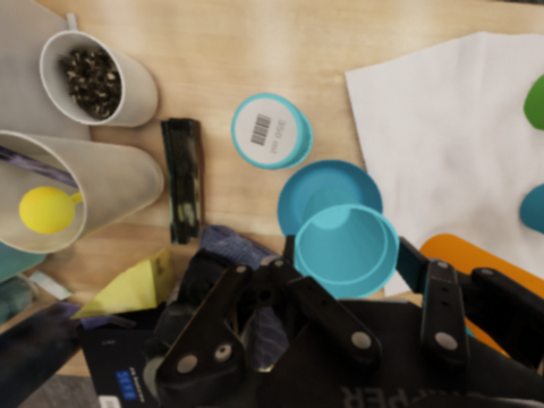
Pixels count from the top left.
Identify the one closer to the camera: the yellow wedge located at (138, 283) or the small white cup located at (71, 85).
small white cup
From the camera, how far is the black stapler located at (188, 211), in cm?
28.9
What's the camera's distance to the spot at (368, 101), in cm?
23.1
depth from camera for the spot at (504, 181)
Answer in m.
0.215
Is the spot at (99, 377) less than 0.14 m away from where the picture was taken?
No
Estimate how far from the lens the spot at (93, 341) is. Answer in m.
0.330
